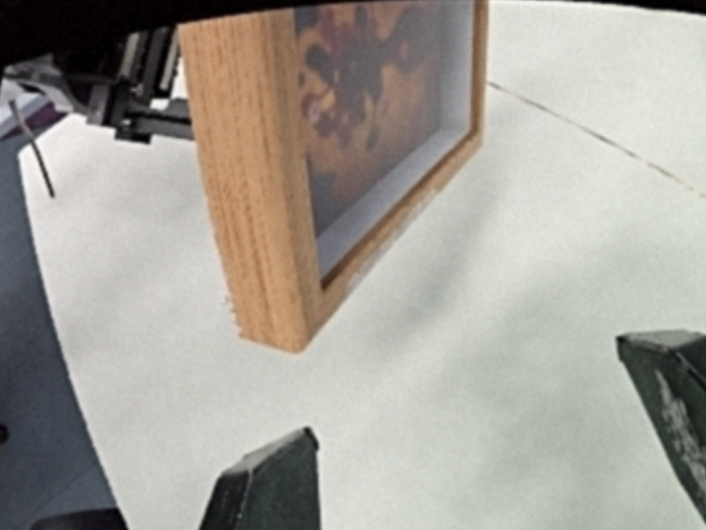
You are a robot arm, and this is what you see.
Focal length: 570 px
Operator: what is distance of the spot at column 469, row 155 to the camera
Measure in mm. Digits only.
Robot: 260
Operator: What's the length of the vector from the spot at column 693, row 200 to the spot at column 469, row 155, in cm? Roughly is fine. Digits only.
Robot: 18
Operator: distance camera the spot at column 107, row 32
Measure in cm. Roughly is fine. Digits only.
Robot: 2
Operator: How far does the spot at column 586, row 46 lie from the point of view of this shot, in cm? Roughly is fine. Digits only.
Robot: 47
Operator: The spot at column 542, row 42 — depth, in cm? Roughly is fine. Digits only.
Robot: 49
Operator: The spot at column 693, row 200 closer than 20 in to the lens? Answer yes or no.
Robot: Yes.
